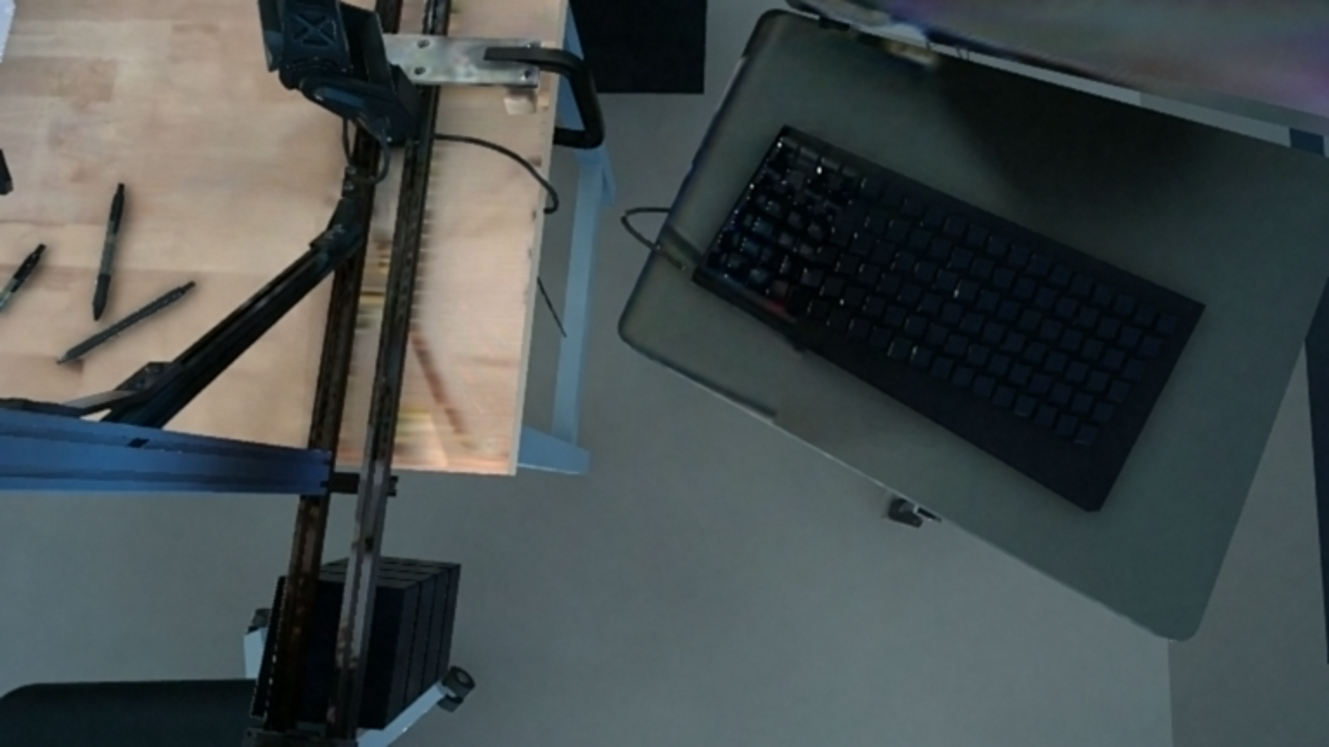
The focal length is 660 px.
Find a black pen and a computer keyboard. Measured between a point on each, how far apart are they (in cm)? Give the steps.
Black pen: pixel (102, 287), depth ~ 65.2 cm
Computer keyboard: pixel (852, 284), depth ~ 54.9 cm
Offset in the image plane ~ 71.1 cm
Depth offset = 65.2 - 54.9 = 10.3 cm
Straight-line distance = sqrt(offset in the image plane**2 + depth offset**2) = sqrt(71.1**2 + 10.3**2) = 71.8 cm
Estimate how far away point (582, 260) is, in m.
1.310
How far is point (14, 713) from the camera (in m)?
0.914
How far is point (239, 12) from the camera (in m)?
0.712
